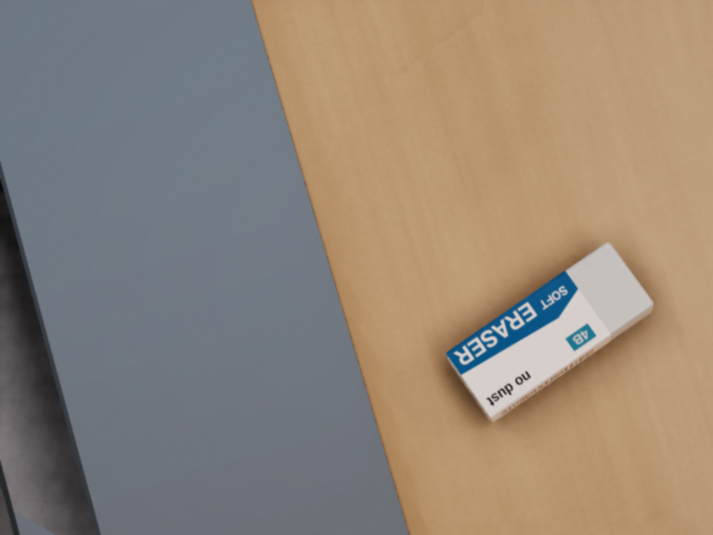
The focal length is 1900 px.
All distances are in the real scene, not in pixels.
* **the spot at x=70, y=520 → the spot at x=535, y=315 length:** 23.8 inches
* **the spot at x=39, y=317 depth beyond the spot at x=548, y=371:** 23.2 inches
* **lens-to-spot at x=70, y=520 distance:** 37.9 inches
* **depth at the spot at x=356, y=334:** 16.3 inches
